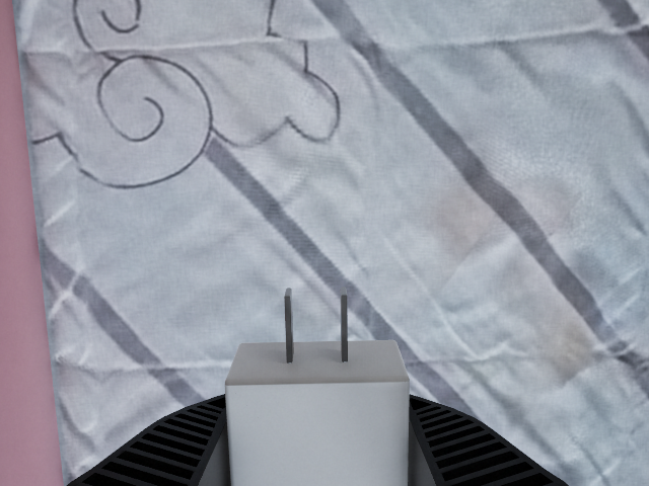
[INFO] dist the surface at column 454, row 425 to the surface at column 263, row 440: 4 cm
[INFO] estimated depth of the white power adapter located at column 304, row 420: 11 cm
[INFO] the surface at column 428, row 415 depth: 11 cm
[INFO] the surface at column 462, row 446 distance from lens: 11 cm
